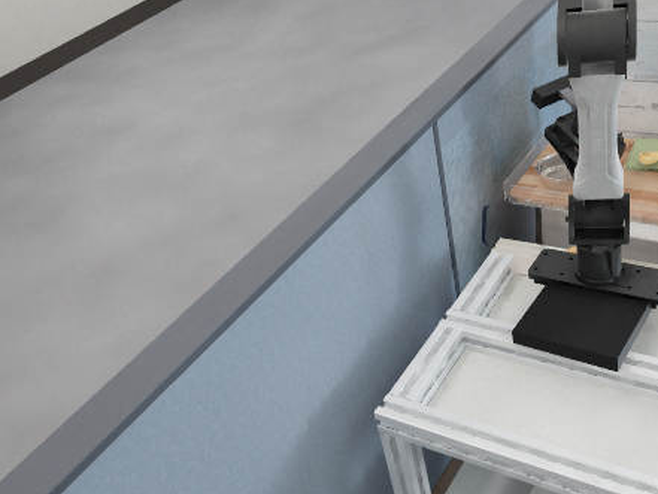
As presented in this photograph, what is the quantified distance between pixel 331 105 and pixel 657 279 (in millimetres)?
2178

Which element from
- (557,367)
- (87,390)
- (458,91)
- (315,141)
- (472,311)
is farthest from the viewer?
(315,141)

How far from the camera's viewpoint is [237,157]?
2.97 m

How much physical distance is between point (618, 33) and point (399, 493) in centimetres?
69.2

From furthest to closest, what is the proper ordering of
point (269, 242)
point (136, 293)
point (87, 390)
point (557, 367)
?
point (136, 293) → point (87, 390) → point (557, 367) → point (269, 242)

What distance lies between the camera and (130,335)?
86.93 inches

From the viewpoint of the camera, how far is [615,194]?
1.08m

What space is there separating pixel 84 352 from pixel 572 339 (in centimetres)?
148.9

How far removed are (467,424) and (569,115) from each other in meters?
0.59

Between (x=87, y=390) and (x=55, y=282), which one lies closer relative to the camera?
(x=87, y=390)

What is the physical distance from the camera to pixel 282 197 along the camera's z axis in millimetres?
2657

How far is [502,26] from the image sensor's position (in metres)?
1.50

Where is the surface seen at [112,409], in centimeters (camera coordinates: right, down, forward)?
(-22.6, 17.0, 84.3)

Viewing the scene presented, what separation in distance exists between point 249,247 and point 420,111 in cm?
125.9

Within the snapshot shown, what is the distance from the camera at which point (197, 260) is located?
2.45 meters

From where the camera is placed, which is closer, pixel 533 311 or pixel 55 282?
pixel 533 311

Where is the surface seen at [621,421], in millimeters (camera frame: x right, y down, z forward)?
(380, 227, 1033)

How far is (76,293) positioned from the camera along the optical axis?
2.44m

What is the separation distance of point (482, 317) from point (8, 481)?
0.69 metres

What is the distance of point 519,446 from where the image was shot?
99.6 centimetres

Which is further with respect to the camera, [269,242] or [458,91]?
[458,91]

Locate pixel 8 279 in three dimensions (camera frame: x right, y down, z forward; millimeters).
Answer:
(-1021, 105, 2581)

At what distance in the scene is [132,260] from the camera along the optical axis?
2526 mm
